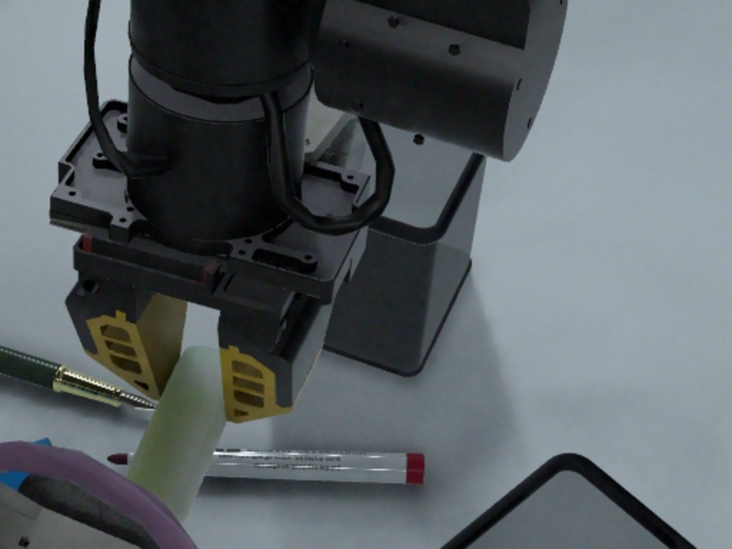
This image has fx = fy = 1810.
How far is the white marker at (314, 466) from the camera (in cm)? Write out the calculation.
Real span ≈ 1.2 cm
Opposite edges: (314, 480), (315, 450)
Span in pixels = √((315 − 314)² + (480 − 450)²) = 30 px
Distance from the camera = focal length × real span / span in pixels = 1810 × 1.2 / 30 = 72.4 cm
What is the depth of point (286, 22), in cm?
52.7
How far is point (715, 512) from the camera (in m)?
0.75
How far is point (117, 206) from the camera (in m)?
0.58
